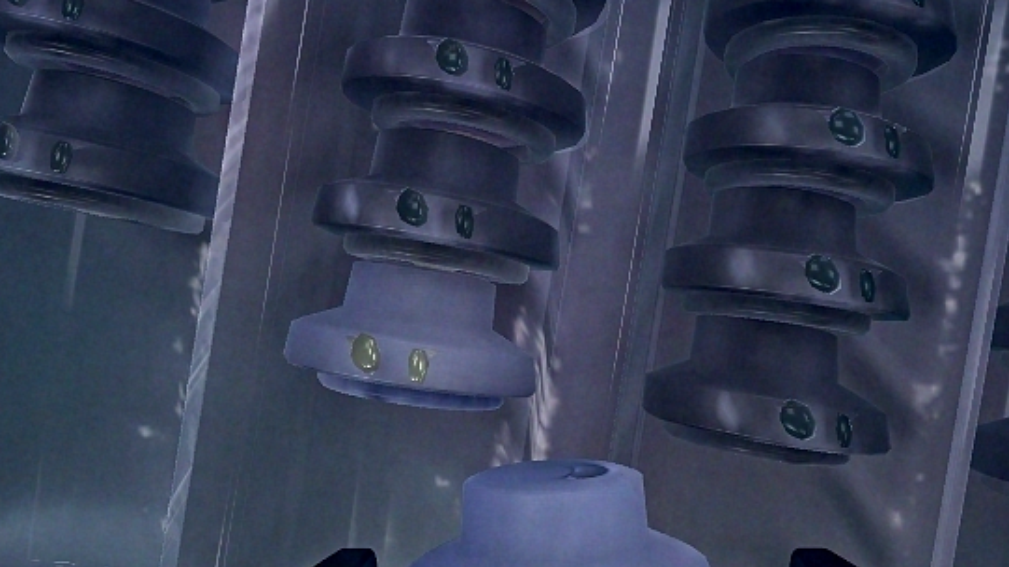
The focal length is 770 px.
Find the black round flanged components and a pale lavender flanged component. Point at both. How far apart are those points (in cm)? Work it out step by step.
Black round flanged components: at (793, 416), depth ≈ 10.4 cm
Pale lavender flanged component: at (547, 541), depth ≈ 8.7 cm
Gap across the image ≈ 3.5 cm
Depth gap = 10.4 − 8.7 = 1.7 cm
Total distance = √(gap across the image² + depth gap²) = √(3.5² + 1.7²) = 3.9 cm
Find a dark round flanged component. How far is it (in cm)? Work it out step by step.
Location: (60, 131)
Opposite edges: (83, 214), (110, 78)
Size in the image = √((110 − 83)² + (214 − 78)²) = 139 px
Real size ≈ 2.1 cm
Distance = focal length × real size ÷ size in the image = 770 × 2.1 ÷ 139 = 11.6 cm
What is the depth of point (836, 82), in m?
0.113
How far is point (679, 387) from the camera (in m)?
0.112
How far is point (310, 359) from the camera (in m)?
0.108
